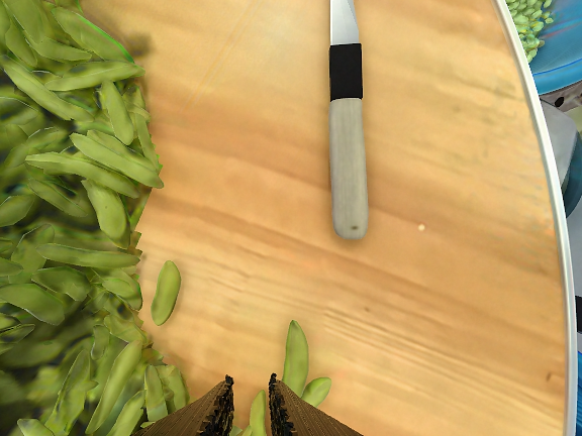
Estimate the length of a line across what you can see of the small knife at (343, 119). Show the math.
Real span ≈ 1.8 cm
Endpoints: (328, 120), (361, 118)
Span in the image = sqrt((361 - 328)^2 + (120 - 118)^2) = 33 px
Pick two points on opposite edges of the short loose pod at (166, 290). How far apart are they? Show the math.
Real span ≈ 3.9 cm
Endpoints: (158, 325), (173, 263)
Span in the image = sqrt((173 - 158)^2 + (325 - 263)^2) = 64 px
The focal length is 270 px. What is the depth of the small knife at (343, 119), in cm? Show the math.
Distance from the camera = focal length * real span / span in the image = 270 * 1.8 / 33 = 14.7 cm
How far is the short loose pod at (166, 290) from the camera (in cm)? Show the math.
Distance from the camera = focal length * real span / span in the image = 270 * 3.9 / 64 = 16.5 cm
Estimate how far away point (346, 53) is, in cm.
15.3
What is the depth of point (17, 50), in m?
0.145
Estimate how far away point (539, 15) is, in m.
0.387
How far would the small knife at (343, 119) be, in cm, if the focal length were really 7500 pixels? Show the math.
Distance from the camera = focal length * real span / span in the image = 7500 * 1.8 / 33 = 409.1 cm
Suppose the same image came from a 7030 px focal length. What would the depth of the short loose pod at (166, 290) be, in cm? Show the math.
Distance from the camera = focal length * real span / span in the image = 7030 * 3.9 / 64 = 428.4 cm
